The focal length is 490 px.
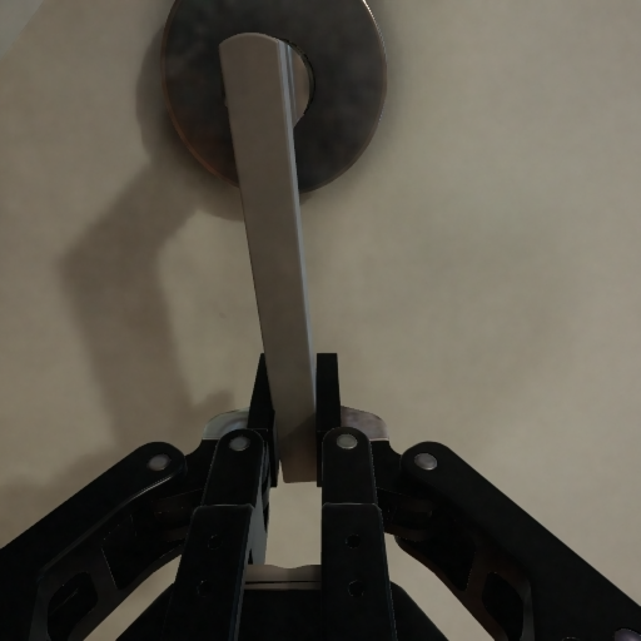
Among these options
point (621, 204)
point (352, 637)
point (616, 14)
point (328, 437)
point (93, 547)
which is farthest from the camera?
point (621, 204)

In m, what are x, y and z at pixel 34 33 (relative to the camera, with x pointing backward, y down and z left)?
(-0.146, -0.086, 0.085)

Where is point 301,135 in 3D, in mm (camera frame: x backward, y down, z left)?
(-150, -57, 6)

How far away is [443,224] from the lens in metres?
0.177

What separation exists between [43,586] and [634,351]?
0.718 ft

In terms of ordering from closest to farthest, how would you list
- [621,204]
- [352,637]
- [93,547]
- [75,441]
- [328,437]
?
1. [352,637]
2. [93,547]
3. [328,437]
4. [621,204]
5. [75,441]

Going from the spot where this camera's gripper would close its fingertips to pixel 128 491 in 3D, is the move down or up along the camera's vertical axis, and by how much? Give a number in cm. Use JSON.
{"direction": "down", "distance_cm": 1.8}

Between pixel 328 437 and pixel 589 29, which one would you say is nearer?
pixel 328 437

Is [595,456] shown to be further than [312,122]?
Yes

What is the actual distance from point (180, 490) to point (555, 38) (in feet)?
0.546

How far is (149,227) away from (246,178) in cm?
8.5

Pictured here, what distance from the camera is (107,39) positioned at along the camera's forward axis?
14.7cm

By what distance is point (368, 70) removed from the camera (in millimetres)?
142

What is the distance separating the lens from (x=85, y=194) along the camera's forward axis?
169 millimetres

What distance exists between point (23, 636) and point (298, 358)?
7.5 cm

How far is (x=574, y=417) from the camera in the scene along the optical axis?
0.729 ft

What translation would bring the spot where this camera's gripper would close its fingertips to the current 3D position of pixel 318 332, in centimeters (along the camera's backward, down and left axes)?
(-3.4, -1.4, -0.6)

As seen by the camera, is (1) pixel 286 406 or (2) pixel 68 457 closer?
(1) pixel 286 406

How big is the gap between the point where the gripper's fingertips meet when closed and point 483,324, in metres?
0.082

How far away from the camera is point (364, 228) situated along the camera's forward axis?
0.177m

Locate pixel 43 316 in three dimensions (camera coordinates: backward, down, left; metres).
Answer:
(-0.192, -0.002, 0.109)

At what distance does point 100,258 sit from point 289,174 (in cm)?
10.8

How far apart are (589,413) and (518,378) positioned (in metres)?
0.041

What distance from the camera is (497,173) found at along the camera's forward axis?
0.168m

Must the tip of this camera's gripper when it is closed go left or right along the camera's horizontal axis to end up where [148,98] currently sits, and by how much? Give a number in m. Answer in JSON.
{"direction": "left", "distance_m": 0.048}

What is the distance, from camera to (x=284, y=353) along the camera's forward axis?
4.89 inches

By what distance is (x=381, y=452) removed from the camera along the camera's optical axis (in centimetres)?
12.3
